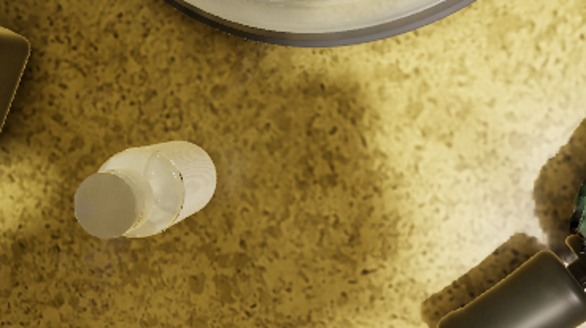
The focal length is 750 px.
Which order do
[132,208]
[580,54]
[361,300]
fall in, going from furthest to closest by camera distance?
[361,300]
[580,54]
[132,208]

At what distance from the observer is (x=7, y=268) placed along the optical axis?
1.231ft

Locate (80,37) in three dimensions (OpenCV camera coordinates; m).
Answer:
(-0.102, -0.061, 0.359)

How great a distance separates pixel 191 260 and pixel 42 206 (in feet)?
0.26

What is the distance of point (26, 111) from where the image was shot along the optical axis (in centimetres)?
36.6

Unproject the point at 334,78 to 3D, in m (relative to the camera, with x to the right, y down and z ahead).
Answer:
(0.019, -0.039, 0.343)

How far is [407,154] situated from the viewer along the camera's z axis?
13.45 inches

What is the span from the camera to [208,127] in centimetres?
35.4

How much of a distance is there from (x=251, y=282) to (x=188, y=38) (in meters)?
0.12

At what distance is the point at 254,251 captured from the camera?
1.168 ft

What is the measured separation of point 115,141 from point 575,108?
211mm

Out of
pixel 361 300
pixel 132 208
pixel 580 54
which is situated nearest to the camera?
pixel 132 208

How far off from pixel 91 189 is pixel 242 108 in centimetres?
10.6

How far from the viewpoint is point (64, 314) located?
373 mm

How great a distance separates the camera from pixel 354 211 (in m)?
0.35

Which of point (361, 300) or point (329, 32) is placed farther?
point (361, 300)

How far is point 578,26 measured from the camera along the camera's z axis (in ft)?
1.07

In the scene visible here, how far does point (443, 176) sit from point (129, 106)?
0.15 meters

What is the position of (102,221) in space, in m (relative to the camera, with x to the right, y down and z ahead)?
(-0.067, 0.020, 0.263)

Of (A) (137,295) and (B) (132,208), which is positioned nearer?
(B) (132,208)

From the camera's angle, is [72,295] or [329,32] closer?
[329,32]

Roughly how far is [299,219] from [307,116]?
0.05m

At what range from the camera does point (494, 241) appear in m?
0.34
